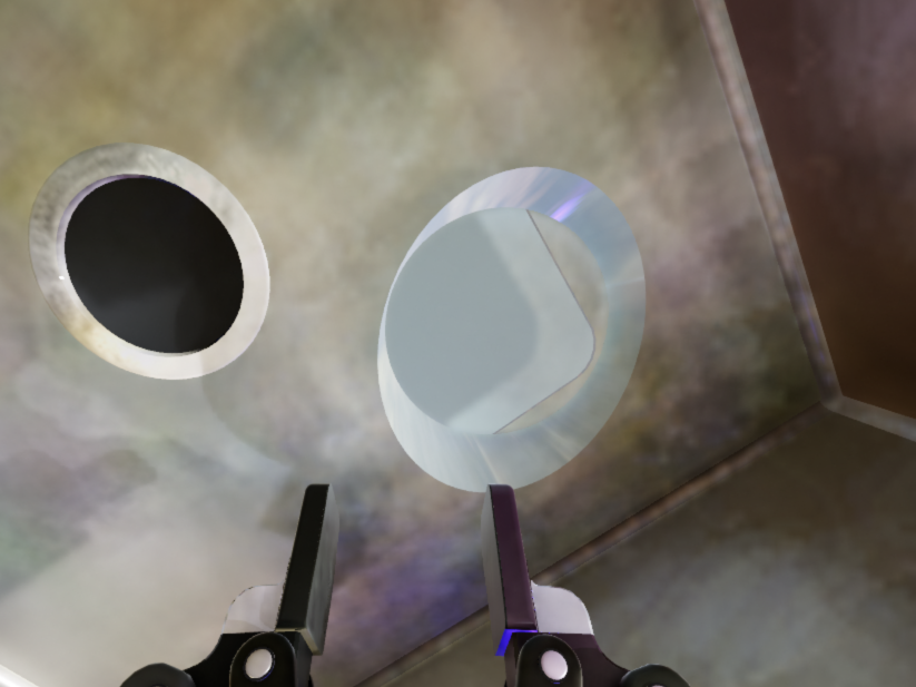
Q: I'm about to grab the translucent bowl seen at (479, 359). How wide is it (inches)? Answer in a sentence.
A: The span of the translucent bowl seen at (479, 359) from edge to edge is 5.2 inches.
Q: How far from the camera would you say the translucent bowl seen at (479, 359) is (inches)? Answer in a sentence.
A: Looking through the camera, the translucent bowl seen at (479, 359) is about 8.7 inches away.
